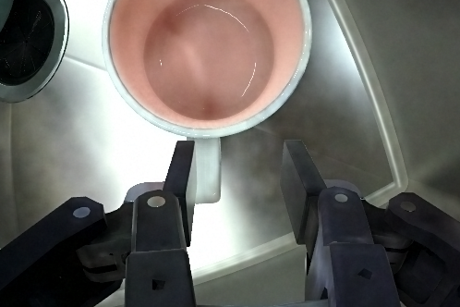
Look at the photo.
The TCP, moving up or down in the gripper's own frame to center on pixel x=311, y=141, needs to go 40 millimeters down.
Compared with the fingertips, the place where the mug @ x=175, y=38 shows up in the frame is higher.
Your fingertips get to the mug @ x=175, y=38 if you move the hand 42 millimeters to the left, 36 millimeters up and 121 millimeters forward.
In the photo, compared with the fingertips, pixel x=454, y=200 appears lower.
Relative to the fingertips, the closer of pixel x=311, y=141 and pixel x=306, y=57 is pixel x=306, y=57.
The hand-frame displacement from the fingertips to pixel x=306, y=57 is 31 millimeters to the right, 37 millimeters up and 28 millimeters forward.
